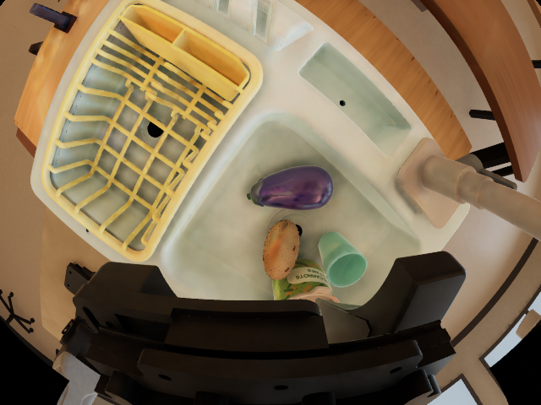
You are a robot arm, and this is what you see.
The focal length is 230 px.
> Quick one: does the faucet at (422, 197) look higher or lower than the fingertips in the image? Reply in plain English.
The faucet at (422, 197) is higher in the image.
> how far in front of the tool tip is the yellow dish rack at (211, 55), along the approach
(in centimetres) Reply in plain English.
The yellow dish rack is 5.4cm ahead.
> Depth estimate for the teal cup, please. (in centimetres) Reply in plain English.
The teal cup sits about 23.6cm away.
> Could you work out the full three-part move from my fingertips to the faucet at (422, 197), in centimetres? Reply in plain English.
Move the gripper 12.4cm to the right, 6.5cm up and 4.4cm forward.
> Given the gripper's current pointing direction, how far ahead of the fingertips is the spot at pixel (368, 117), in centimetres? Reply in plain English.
That'd be 8.9cm.
